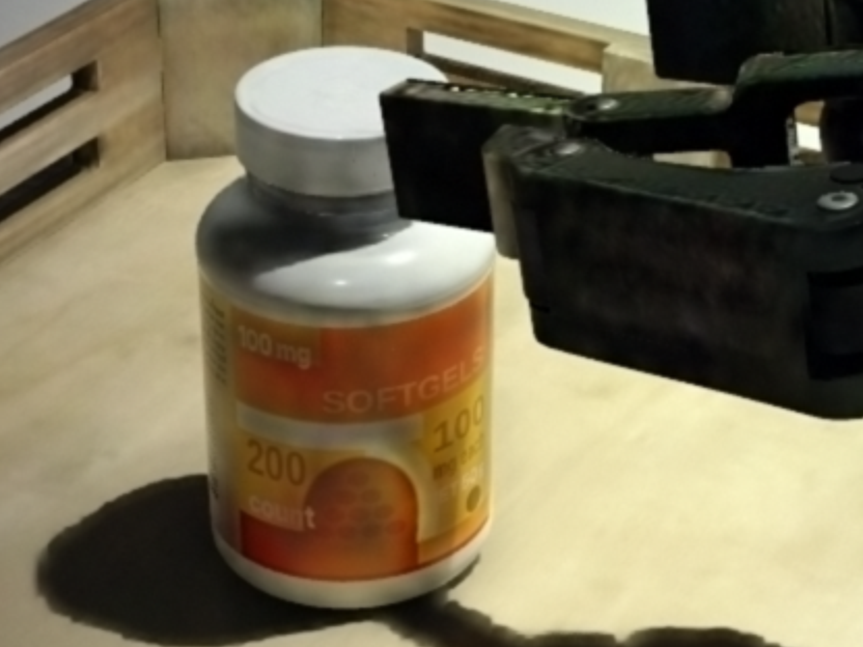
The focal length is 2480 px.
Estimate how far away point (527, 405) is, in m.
0.546
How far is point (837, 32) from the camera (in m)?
0.417
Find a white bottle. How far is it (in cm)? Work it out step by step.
Location: (364, 509)
Edge pixels: (203, 388), (493, 390)
Span in the image = √((493 - 203)² + (390 - 388)²) = 290 px
Real span ≈ 5.4 cm
Distance from the camera = focal length × real span / span in the image = 2480 × 5.4 / 290 = 46.2 cm
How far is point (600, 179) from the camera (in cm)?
32.5
